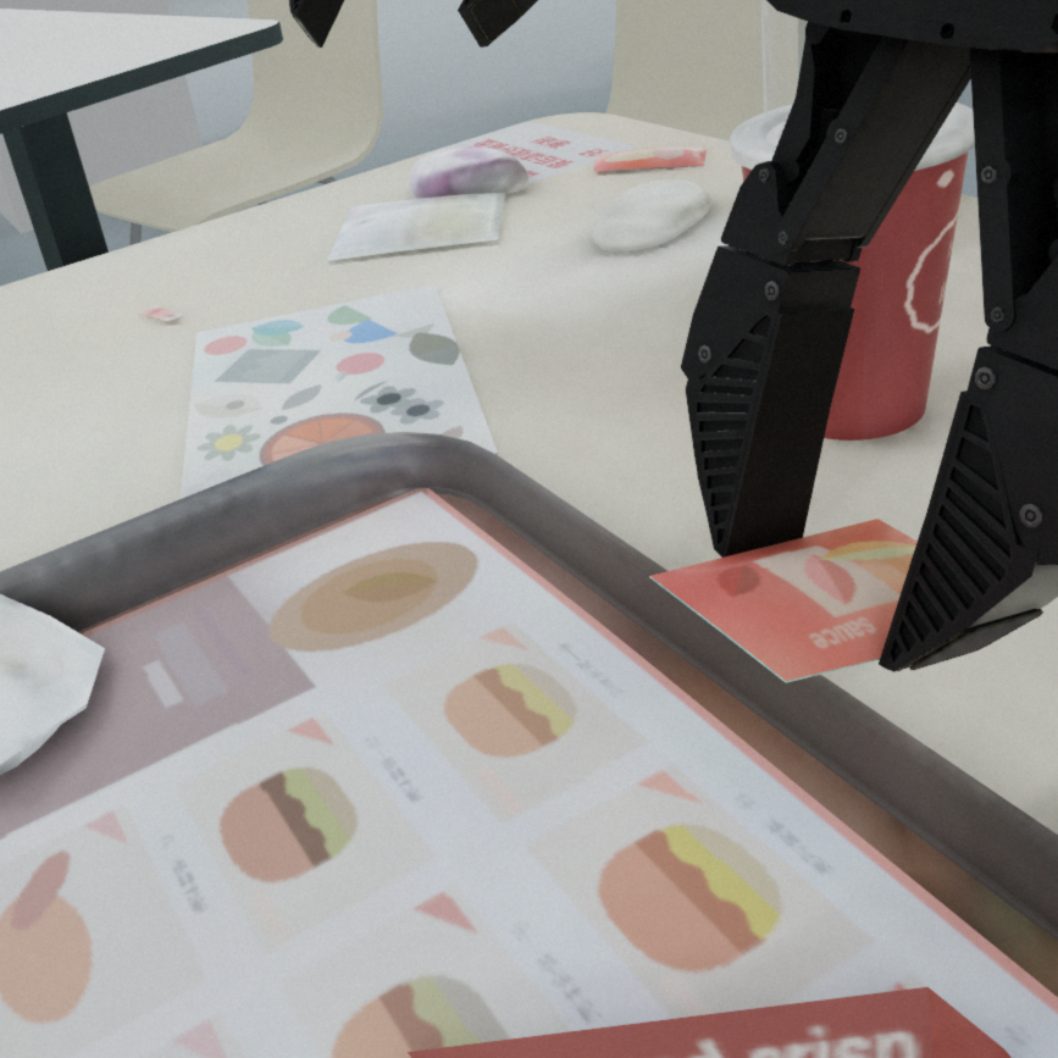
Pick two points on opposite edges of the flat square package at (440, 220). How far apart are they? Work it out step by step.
Actual size: about 11.2 cm
Endpoints: (339, 234), (502, 213)
Apparent size = sqrt((502 - 339)^2 + (234 - 213)^2) = 164 px
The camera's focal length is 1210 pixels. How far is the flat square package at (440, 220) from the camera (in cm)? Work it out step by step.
Distance = focal length * actual size / apparent size = 1210 * 11.2 / 164 = 82.6 cm
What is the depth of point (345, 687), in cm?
40.5
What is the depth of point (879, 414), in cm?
49.4
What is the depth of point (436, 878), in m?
0.329
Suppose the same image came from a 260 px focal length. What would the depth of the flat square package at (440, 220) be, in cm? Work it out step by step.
Distance = focal length * actual size / apparent size = 260 * 11.2 / 164 = 17.8 cm
